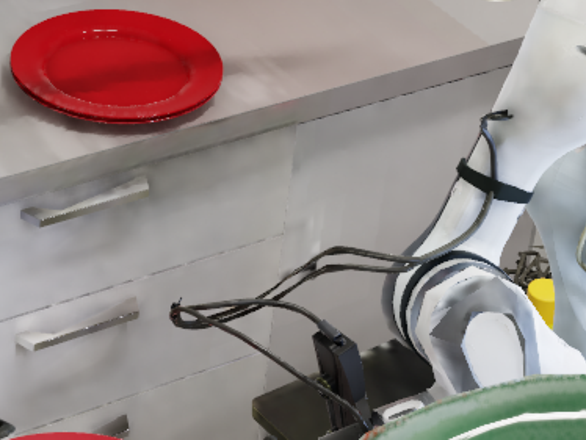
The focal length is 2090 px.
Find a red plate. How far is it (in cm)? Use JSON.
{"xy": [132, 54], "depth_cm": 262.7}
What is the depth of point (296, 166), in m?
2.685
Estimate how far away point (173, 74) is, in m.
2.591
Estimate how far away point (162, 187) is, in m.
2.570
